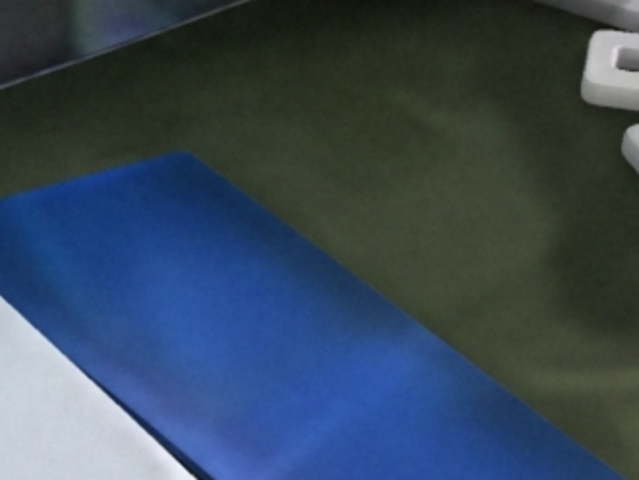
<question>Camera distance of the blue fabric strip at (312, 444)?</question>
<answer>16.7 centimeters</answer>
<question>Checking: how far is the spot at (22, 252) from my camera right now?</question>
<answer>19.3 centimeters</answer>
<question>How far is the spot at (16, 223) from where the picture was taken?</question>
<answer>19.8 centimeters</answer>
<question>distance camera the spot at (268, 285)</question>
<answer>18.9 centimeters</answer>
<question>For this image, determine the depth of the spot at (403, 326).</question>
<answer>18.3 centimeters</answer>
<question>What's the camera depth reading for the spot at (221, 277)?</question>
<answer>19.0 centimeters</answer>
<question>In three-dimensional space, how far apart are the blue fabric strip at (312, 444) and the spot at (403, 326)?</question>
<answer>2.4 centimeters</answer>
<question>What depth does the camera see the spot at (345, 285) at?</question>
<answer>18.9 centimeters</answer>
